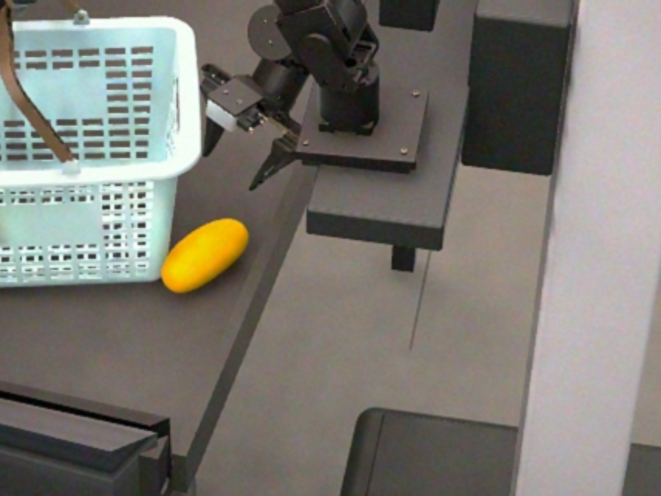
Between the yellow mango near 198,253 and the light blue basket near 51,99, how far is it? Round it. Spell it out. twenty-nine centimetres
Depth of the yellow mango near 198,253 from the viewer? Round it. Spell it out. two hundred twenty-nine centimetres
Can you estimate how far point 384,121 is from point 336,473? Round it. Spell it out. one hundred twenty-five centimetres
How much distance separates the camera from the light blue basket near 51,99? Round it. Spell it out. two hundred forty-one centimetres
